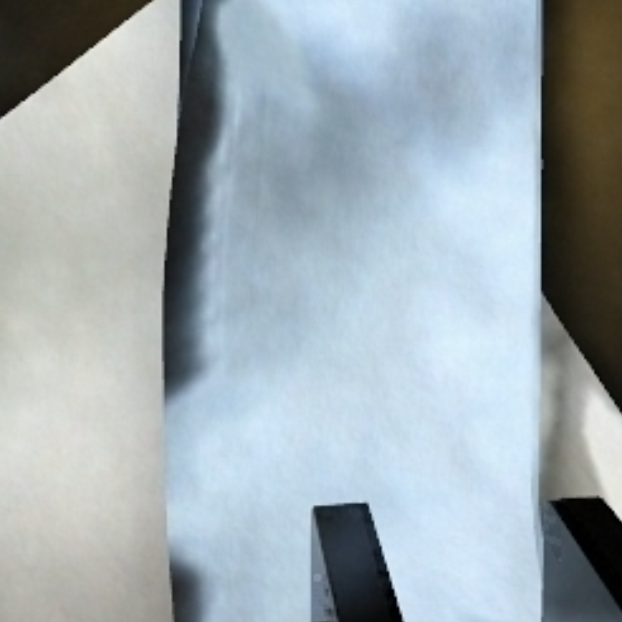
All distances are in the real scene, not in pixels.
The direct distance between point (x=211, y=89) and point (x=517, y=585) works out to 12.4 centimeters.
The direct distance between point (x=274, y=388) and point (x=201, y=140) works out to 5.3 centimeters.
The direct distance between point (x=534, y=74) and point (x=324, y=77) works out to 5.0 centimeters.
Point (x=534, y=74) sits 28.0 centimeters from the camera.
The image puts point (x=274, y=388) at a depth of 26.1 centimeters.
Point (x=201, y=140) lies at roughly 23.9 centimeters from the camera.
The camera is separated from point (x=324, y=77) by 25.7 centimeters.
